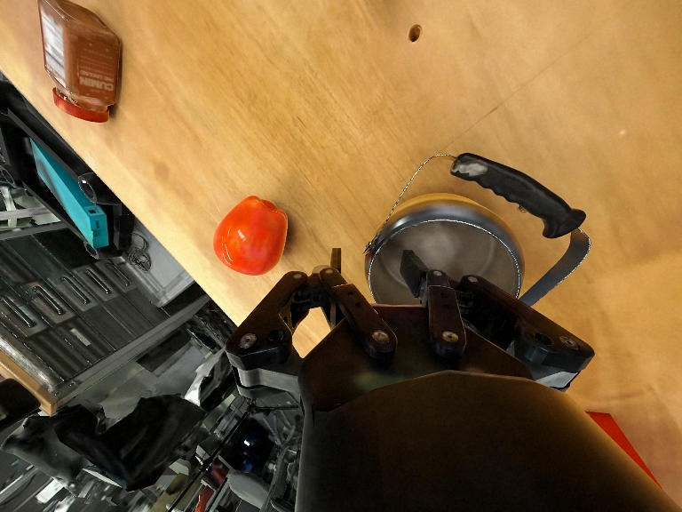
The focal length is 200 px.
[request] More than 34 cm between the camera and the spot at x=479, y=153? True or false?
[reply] False
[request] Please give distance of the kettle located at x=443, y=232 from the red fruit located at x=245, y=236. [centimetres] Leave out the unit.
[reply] 19.2
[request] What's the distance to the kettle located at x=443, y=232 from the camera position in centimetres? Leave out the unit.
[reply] 19.7
